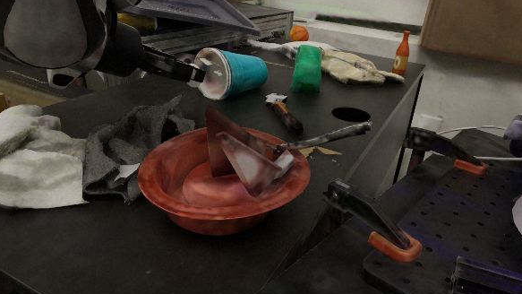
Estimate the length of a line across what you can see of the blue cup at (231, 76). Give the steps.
Real size ≈ 7.7 cm
Opposite edges: (231, 52), (231, 95)
Size in pixels = 95 − 52 = 43 px
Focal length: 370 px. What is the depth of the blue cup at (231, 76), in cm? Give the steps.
Depth = focal length × real size / size in pixels = 370 × 7.7 / 43 = 66.3 cm
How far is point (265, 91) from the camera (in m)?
0.760
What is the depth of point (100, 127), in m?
0.451
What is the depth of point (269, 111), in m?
0.668
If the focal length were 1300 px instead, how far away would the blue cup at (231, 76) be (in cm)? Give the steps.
Depth = focal length × real size / size in pixels = 1300 × 7.7 / 43 = 232.8 cm
